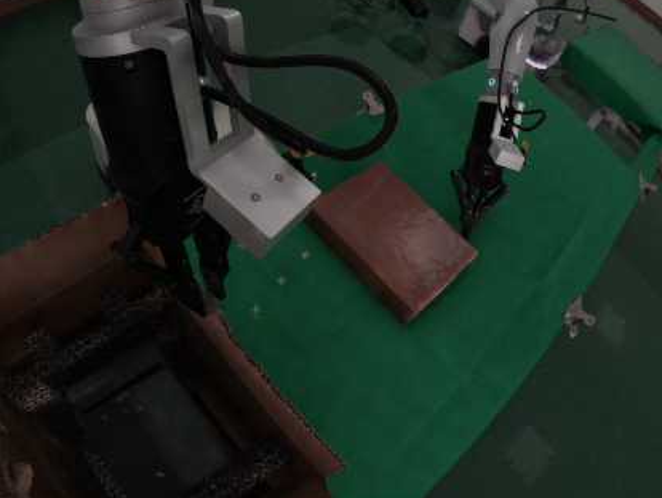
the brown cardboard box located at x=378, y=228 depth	0.720 meters
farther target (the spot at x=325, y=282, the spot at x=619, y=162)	the spot at x=619, y=162
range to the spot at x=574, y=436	1.425 meters
